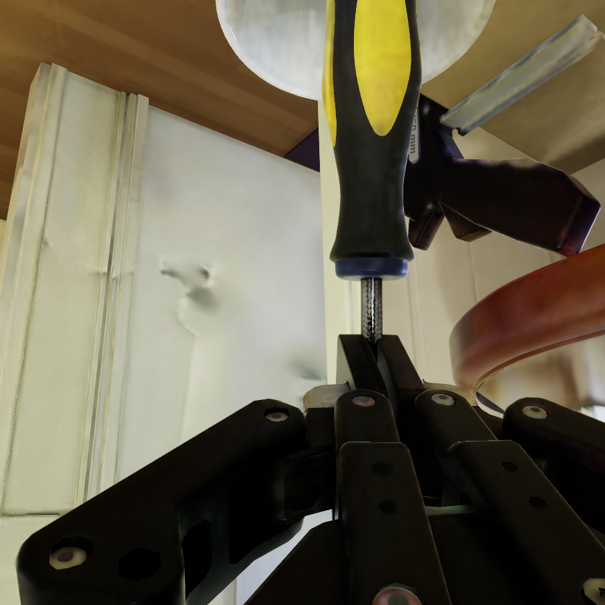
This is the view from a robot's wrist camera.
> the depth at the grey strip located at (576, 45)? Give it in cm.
31.8 cm
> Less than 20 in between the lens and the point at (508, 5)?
yes
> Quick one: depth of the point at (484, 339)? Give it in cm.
34.2 cm
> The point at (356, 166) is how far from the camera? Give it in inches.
6.4 in
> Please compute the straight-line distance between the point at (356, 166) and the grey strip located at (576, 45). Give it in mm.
227 mm
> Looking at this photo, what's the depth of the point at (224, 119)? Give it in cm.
181.2 cm
